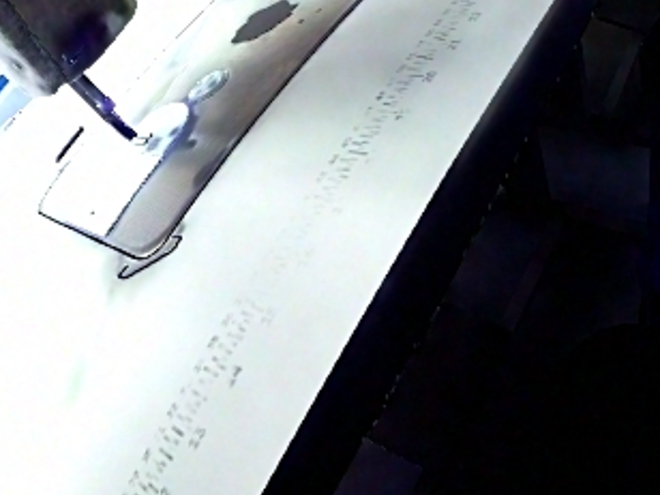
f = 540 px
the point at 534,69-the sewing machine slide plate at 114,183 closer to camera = the point at 534,69
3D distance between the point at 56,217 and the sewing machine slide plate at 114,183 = 58 mm
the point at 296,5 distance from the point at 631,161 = 953 mm
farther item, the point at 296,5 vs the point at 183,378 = the point at 296,5
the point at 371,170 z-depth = 213 mm
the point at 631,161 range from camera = 1027 mm
